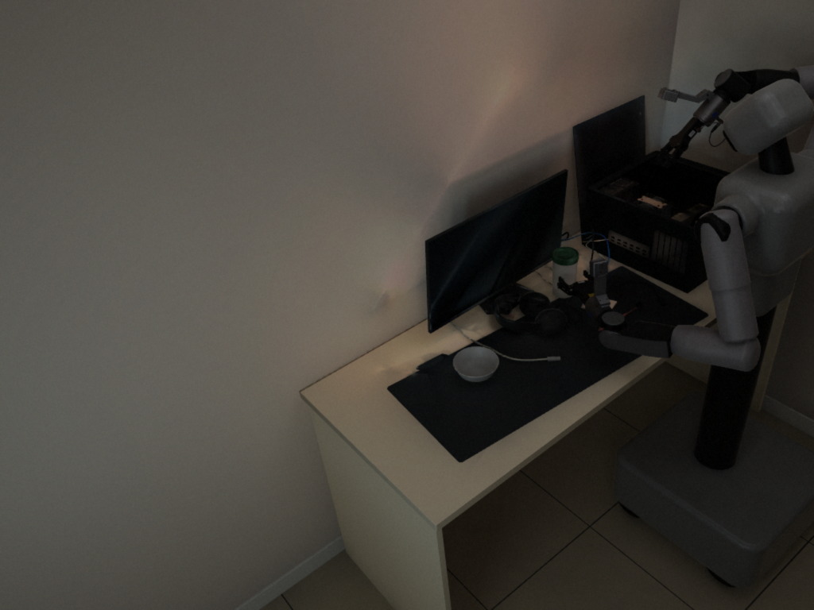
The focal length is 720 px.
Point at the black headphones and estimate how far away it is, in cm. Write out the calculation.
Pixel: (540, 306)
Endpoints: (492, 306), (566, 317)
Size in the image = √((566 - 492)² + (317 - 306)²) = 75 px
Physical size ≈ 22.2 cm
Depth = focal length × physical size / size in the image = 720 × 22.2 / 75 = 213.1 cm
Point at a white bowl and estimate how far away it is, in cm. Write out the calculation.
Pixel: (485, 367)
Endpoints: (453, 364), (499, 364)
Size in the image = 499 - 453 = 46 px
Physical size ≈ 12.5 cm
Depth = focal length × physical size / size in the image = 720 × 12.5 / 46 = 195.7 cm
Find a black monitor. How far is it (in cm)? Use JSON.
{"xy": [474, 245], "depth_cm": 201.0}
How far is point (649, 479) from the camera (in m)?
2.268
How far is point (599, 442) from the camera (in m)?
2.732
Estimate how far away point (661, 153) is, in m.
2.076
